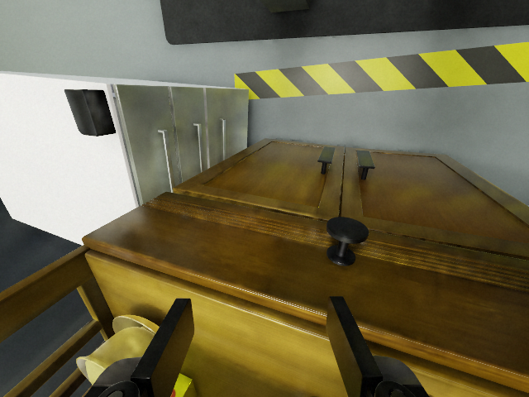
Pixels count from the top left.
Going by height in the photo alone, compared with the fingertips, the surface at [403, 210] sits higher.
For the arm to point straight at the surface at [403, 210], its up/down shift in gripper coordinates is 2.7 centimeters down.
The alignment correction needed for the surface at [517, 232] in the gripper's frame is 37.0 centimeters right and 4.1 centimeters down.
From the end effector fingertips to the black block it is 41.6 centimeters.
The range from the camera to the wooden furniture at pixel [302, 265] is 23.9 centimeters.
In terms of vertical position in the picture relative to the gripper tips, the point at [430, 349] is further down.
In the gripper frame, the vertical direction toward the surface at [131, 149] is up.
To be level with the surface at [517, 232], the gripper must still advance 19.2 centimeters.
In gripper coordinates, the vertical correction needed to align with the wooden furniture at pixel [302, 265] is 4.8 centimeters down.
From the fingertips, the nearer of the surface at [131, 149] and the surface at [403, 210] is the surface at [403, 210].
